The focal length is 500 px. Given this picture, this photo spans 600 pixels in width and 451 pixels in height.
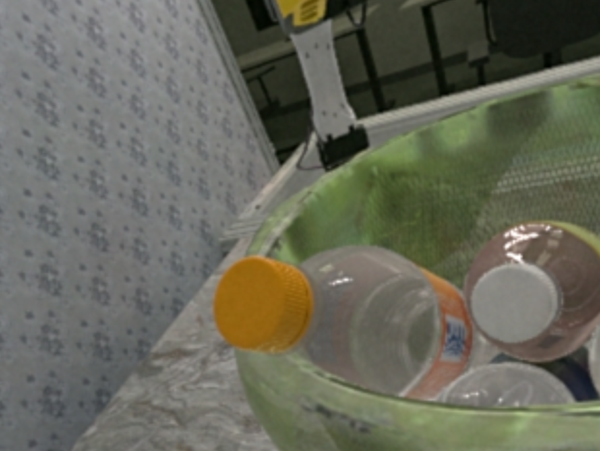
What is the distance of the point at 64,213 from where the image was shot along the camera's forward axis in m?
0.801

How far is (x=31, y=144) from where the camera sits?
782 millimetres

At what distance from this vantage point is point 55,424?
70.1 cm

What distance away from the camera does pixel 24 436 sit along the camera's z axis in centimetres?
66.0

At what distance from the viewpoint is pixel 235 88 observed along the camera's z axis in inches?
50.07

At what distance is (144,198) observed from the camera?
94.7 centimetres

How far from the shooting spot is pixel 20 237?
731 millimetres

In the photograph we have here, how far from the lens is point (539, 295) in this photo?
0.593 ft

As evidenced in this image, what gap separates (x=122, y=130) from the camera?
938 millimetres
